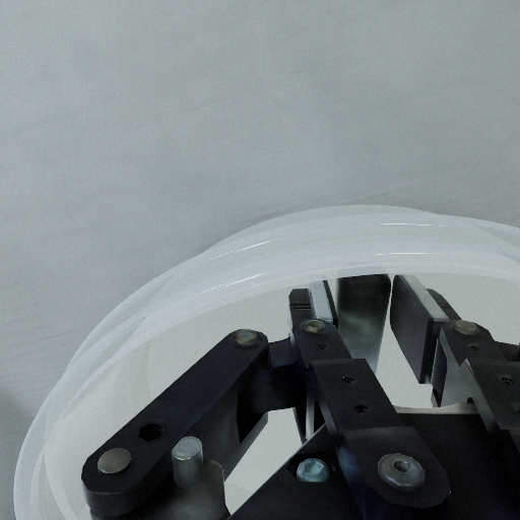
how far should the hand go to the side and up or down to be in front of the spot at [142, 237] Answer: Left by 3.5 in; up by 0.4 in.
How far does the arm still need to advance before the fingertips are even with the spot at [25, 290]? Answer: Approx. 1.7 in.
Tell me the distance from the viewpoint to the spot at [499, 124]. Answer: Approx. 6.9 in.
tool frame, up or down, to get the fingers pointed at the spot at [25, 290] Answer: Down.
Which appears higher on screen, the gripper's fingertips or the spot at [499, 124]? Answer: The spot at [499, 124].
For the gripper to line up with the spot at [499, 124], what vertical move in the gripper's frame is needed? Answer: Up by 2.3 in.
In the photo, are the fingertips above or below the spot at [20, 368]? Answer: Above.
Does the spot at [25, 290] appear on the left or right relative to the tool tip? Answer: Left.
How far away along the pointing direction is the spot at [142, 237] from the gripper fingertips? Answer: Approx. 1.5 in.
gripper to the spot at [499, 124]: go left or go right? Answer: Right.
